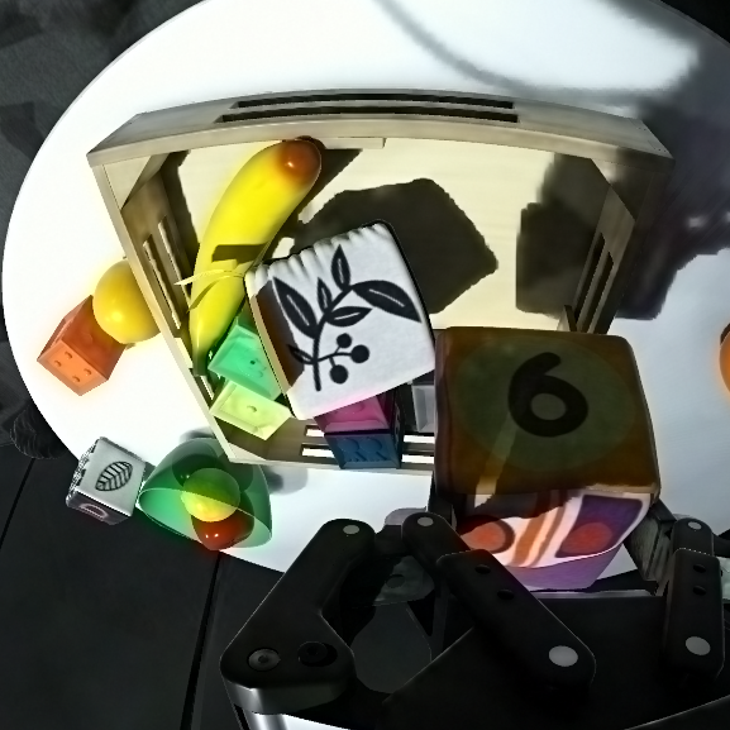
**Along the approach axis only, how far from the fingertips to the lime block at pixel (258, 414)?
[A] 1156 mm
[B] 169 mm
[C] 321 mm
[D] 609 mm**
B

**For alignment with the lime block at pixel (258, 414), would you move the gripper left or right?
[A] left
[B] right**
A

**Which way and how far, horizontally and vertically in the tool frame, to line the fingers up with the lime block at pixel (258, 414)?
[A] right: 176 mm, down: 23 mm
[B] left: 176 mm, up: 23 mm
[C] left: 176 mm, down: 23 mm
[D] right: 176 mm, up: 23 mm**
C

